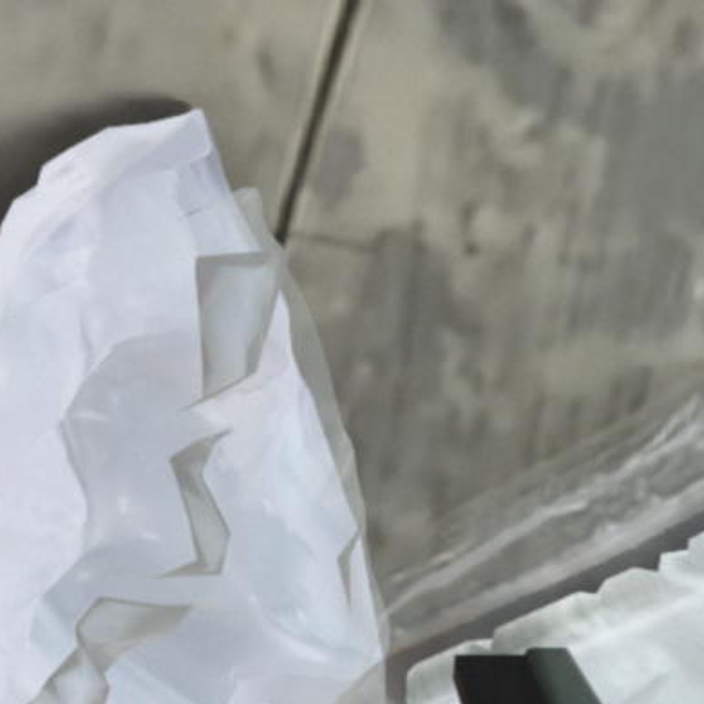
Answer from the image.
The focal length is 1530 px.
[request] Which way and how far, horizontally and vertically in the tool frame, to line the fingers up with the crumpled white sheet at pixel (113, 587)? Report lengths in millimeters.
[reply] left by 1 millimetre, down by 42 millimetres
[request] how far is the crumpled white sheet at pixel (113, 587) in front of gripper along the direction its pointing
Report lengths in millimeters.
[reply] 89 millimetres
